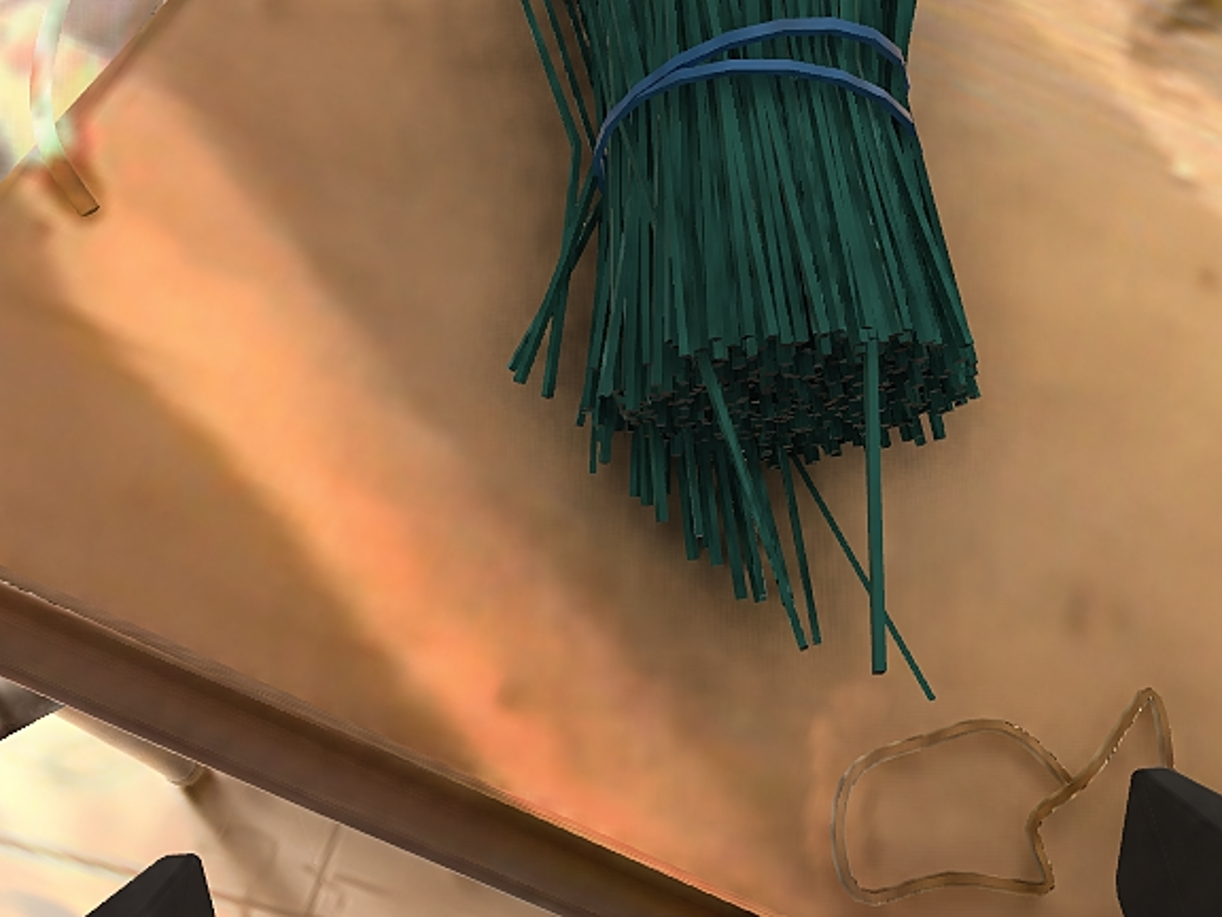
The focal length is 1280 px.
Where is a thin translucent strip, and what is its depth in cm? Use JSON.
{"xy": [45, 32], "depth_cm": 17.7}
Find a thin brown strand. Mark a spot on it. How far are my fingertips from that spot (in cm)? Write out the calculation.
Where the fingertips would meet: at (669, 868), depth ≈ 11.2 cm
Thin brown strand: at (1093, 769), depth ≈ 15.9 cm
Forward = object depth - fingertip depth = 15.9 - 11.2 = 4.7 cm
Right of the fingertips ≈ 5.3 cm
Down from the fingertips ≈ 0.3 cm
Distance = √(forward² + right² + down²) = √(4.7² + 5.3² + 0.3²) = 7.1 cm
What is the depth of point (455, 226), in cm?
17.7
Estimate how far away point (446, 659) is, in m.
0.156
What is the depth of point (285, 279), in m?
0.171
